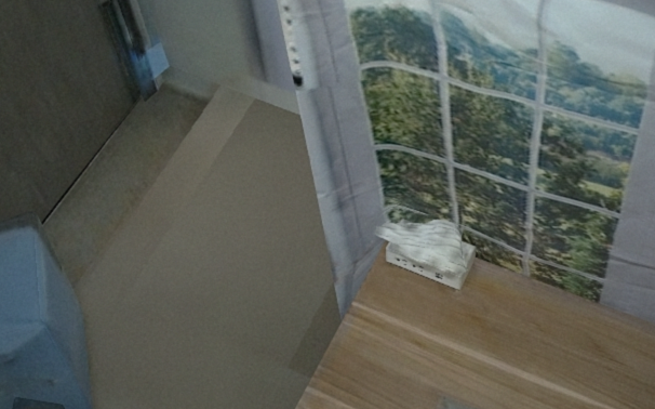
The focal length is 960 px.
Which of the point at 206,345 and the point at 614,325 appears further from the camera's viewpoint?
the point at 206,345

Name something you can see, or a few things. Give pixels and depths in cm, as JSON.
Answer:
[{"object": "crumpled tissue", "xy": [437, 236], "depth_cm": 161.5}, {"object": "white box", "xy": [431, 273], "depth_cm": 163.2}]

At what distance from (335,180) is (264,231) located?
4.192 feet

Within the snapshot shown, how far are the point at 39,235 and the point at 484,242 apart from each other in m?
1.160

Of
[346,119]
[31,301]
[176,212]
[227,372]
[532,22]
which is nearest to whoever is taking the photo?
[532,22]

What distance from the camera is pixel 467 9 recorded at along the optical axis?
117.2cm

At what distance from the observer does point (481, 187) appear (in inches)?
58.13

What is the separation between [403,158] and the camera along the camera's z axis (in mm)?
1503

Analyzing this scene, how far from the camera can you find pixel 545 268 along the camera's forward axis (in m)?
1.594

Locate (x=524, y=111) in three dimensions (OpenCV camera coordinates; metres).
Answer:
(0.263, -0.123, 1.271)

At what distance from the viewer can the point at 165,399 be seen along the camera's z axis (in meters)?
2.504

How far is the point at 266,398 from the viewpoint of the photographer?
2.485 m

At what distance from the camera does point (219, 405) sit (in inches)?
97.82

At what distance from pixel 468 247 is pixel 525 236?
0.126 meters

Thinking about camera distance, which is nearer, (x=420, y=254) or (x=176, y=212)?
(x=420, y=254)

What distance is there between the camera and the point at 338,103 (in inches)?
54.18

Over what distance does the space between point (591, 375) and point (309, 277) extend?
1.232 meters

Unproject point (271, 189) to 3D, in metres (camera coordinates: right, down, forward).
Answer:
(-0.165, -0.043, 2.845)
